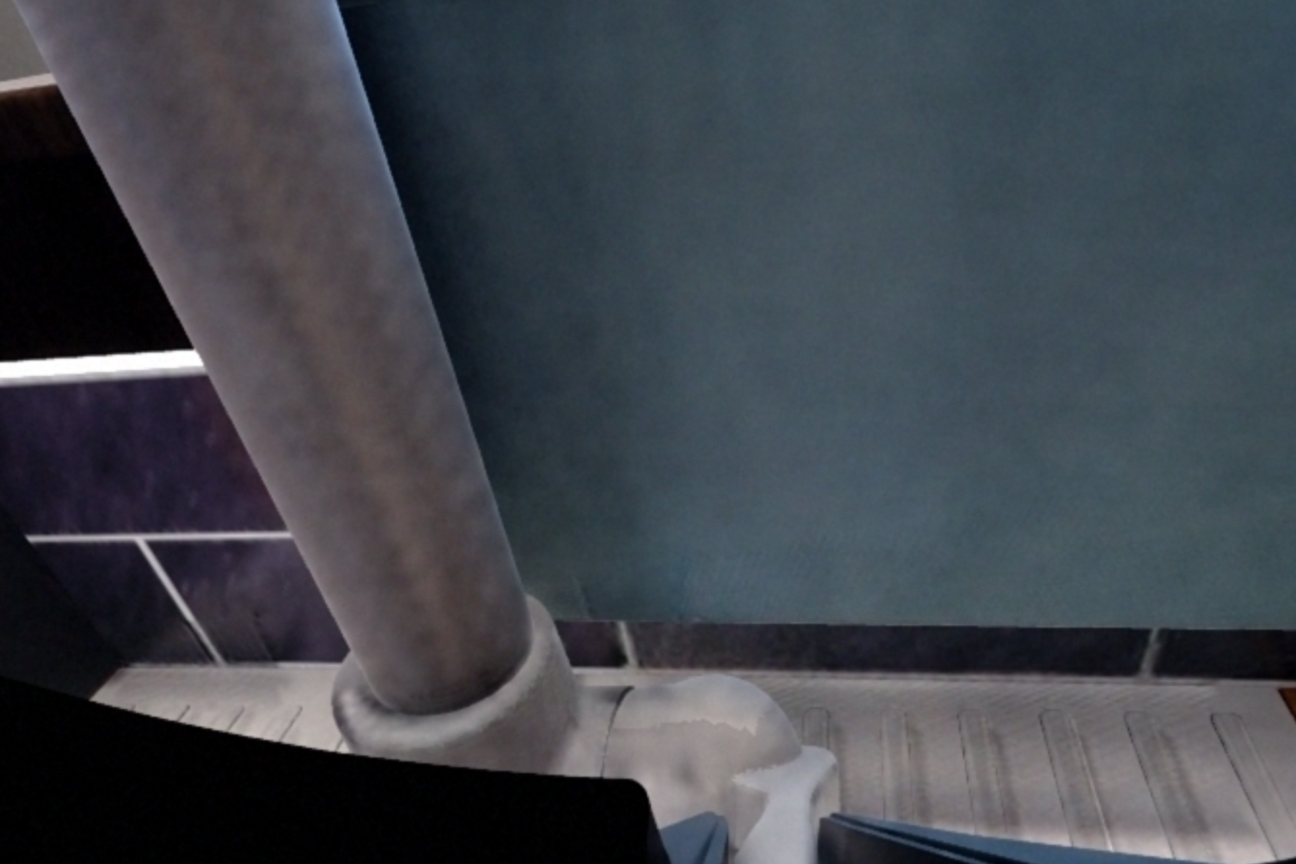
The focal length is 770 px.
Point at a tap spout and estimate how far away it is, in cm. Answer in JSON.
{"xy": [204, 76], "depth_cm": 6.5}
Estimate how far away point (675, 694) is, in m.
0.126
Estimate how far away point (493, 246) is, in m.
0.105
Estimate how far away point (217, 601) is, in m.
0.216
